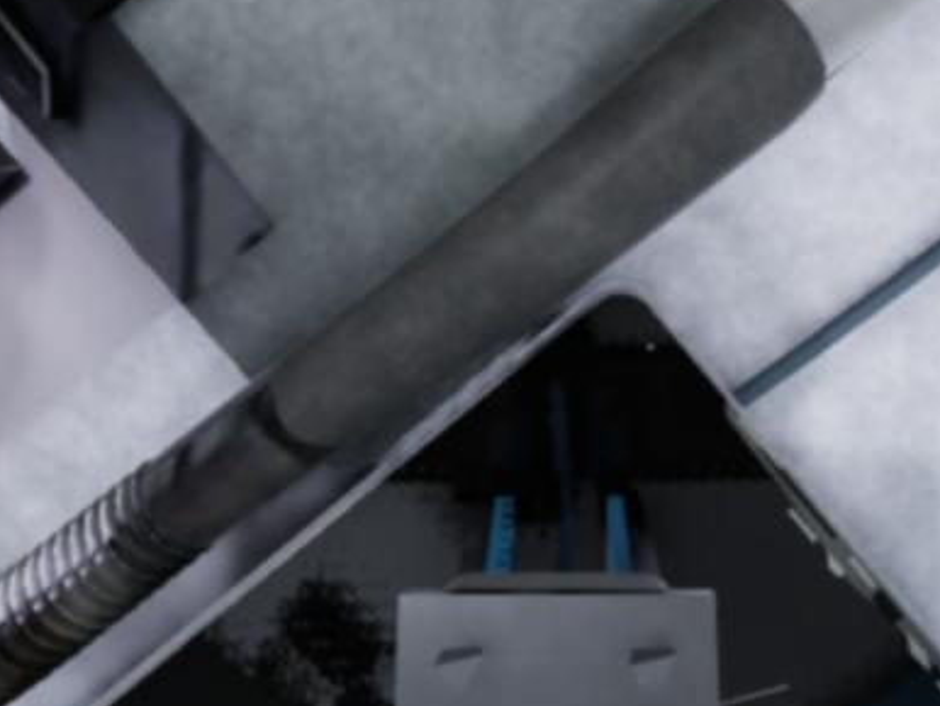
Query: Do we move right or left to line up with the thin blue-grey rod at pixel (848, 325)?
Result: right
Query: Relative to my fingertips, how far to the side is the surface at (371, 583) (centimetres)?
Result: 4.2 left
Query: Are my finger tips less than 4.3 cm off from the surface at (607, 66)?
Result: No.
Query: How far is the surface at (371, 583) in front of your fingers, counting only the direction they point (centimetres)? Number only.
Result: 0.6
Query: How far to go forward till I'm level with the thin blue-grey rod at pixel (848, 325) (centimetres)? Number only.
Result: 1.9
